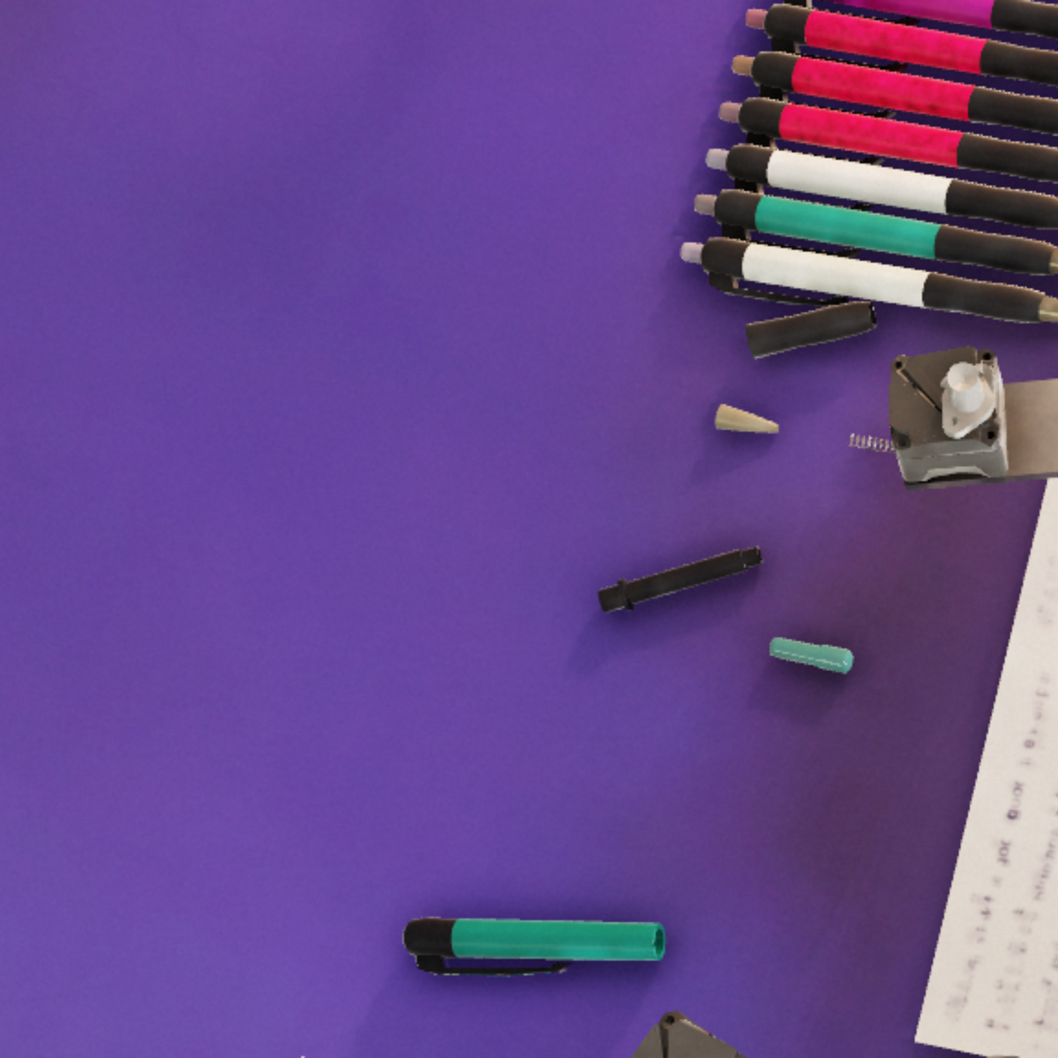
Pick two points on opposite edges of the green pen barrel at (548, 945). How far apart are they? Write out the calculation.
Physical span ≈ 7.9 cm
Endpoints: (404, 945), (664, 945)
Span in the image = 664 - 404 = 260 px
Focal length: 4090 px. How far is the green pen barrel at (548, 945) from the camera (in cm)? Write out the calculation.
Distance from the camera = focal length * physical span / span in the image = 4090 * 7.9 / 260 = 124.3 cm
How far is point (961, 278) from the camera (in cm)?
125.0
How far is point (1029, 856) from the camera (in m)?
1.169
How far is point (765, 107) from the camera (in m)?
1.297
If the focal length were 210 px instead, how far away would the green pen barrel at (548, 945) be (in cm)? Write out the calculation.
Distance from the camera = focal length * physical span / span in the image = 210 * 7.9 / 260 = 6.4 cm
